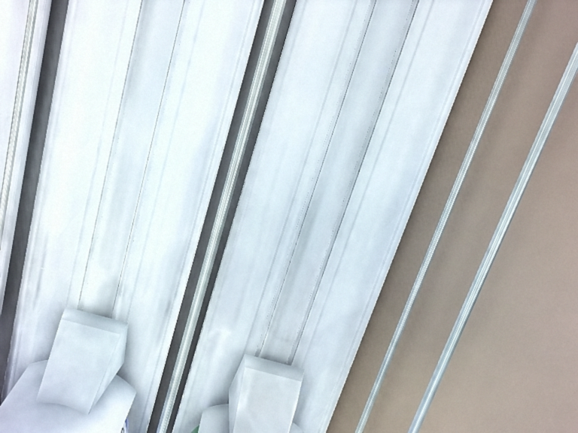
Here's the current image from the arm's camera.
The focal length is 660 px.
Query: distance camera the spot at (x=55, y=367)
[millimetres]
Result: 255 millimetres.
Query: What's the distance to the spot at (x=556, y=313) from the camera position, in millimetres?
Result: 278 millimetres.
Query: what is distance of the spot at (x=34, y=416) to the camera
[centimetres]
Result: 24.2 centimetres.
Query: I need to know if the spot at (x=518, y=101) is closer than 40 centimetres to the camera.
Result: Yep.
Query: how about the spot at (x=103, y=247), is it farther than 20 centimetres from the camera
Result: Yep.
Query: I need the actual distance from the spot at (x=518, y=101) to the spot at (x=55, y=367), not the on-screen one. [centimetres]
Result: 20.3 centimetres.
